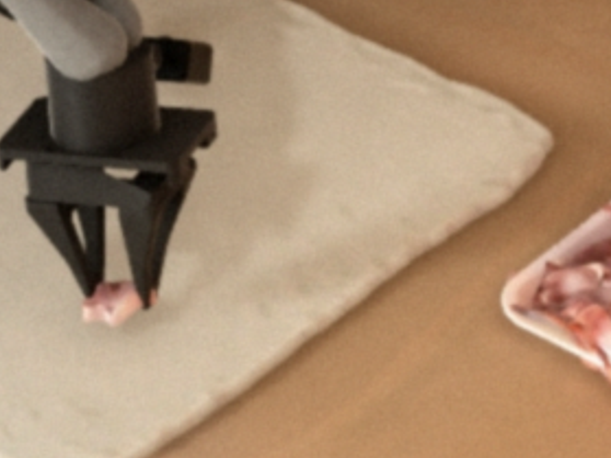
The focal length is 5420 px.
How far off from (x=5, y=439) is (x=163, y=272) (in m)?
0.160

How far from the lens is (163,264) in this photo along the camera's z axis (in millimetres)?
2865

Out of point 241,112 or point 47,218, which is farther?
point 241,112

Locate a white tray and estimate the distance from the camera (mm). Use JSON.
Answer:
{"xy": [520, 296], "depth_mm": 2897}

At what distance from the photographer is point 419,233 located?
2.952 m

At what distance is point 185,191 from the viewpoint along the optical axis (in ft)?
9.351

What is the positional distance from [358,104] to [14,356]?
0.946 feet

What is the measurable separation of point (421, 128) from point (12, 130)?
0.293m

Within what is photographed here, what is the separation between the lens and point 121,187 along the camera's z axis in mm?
2802

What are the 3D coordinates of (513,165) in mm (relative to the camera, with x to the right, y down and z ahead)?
(115, -35, 3000)

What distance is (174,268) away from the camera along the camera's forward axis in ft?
9.617

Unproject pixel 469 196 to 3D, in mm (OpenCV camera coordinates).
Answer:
(90, -18, 2978)

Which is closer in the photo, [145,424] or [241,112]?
[145,424]

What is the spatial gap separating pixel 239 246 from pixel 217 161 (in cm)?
7.9

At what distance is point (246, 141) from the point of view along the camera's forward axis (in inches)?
118.97

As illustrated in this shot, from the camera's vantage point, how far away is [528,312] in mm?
2876

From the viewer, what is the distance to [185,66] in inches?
113.14
